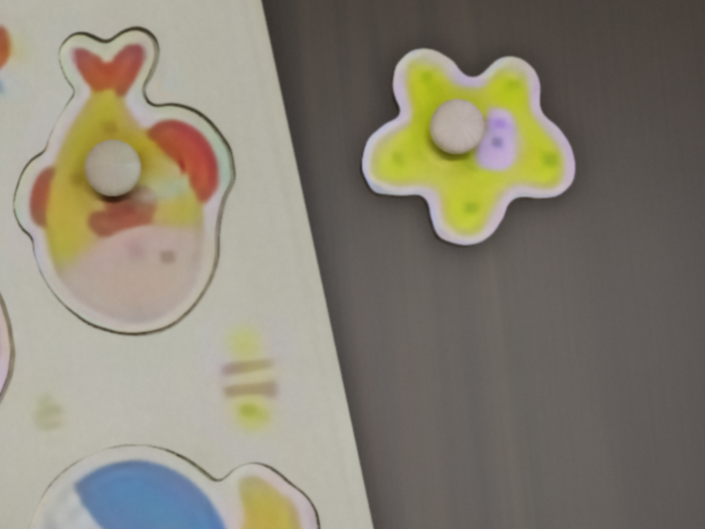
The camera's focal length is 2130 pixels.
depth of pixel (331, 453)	489 mm
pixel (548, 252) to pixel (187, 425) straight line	96 mm
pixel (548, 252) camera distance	509 mm
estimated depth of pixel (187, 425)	486 mm
